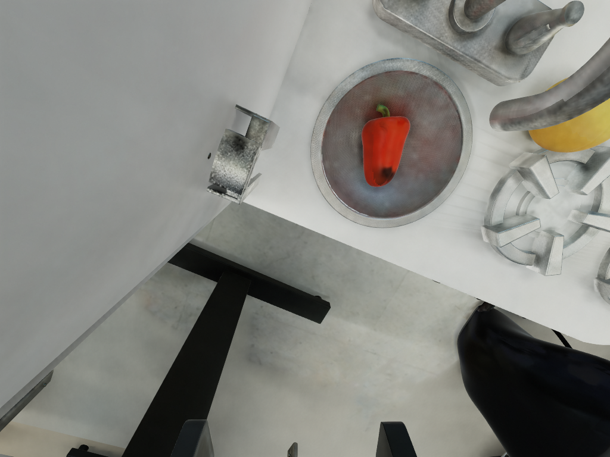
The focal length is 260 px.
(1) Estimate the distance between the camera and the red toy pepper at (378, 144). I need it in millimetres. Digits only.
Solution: 278
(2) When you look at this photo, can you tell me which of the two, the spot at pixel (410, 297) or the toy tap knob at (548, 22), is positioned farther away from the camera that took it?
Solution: spot at pixel (410, 297)
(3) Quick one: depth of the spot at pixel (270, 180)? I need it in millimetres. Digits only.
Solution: 267
